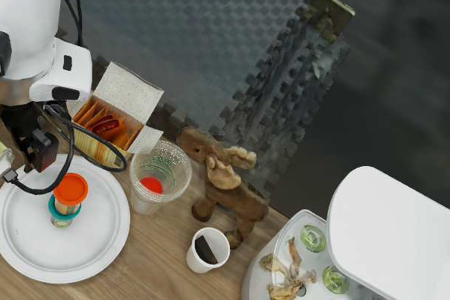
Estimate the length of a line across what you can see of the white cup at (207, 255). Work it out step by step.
Real size ≈ 8.0 cm
Edge pixels: (200, 273), (217, 230)
Size in pixels = sqrt((217 - 200)^2 + (273 - 230)^2) = 46 px
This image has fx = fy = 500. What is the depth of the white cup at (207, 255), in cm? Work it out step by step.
Distance = focal length * real size / size in pixels = 500 * 8.0 / 46 = 87.0 cm
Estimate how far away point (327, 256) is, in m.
0.740
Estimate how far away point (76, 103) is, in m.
0.853
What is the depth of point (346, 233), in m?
0.583
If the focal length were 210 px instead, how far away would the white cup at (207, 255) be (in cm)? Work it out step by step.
Distance = focal length * real size / size in pixels = 210 * 8.0 / 46 = 36.5 cm
